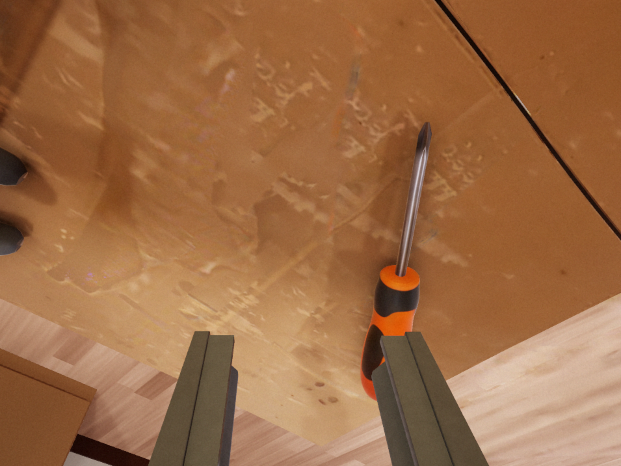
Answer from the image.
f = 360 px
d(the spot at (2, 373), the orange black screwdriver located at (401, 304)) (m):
1.730
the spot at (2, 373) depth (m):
1.289
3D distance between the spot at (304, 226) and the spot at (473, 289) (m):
0.106
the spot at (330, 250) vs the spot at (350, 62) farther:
spot at (330, 250)
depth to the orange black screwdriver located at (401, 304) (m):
0.185
